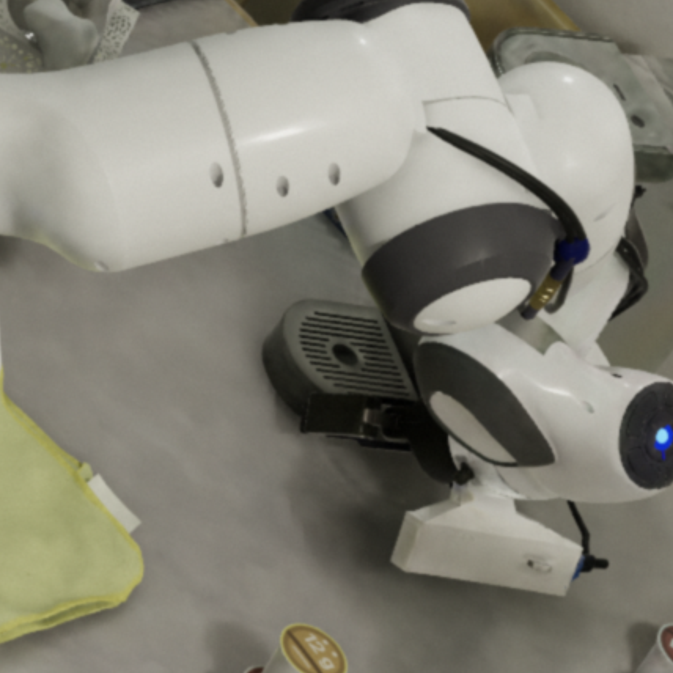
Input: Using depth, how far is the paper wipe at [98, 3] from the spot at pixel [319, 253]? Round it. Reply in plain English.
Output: 0.3 m or so.
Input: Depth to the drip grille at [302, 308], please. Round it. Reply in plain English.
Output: Approximately 3.3 m.
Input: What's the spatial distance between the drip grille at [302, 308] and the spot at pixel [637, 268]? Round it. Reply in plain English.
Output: About 0.4 m apart.
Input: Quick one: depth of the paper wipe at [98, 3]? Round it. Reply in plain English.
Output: The camera is 3.2 m from the paper wipe at [98, 3].
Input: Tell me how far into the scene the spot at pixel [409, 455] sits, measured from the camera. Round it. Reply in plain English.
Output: About 3.3 m from the camera.
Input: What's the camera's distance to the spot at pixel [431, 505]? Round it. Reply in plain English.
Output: About 3.1 m from the camera.
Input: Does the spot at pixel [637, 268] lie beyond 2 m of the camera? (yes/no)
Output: Yes
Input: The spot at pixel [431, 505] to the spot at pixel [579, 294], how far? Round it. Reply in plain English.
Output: The distance is about 0.2 m.
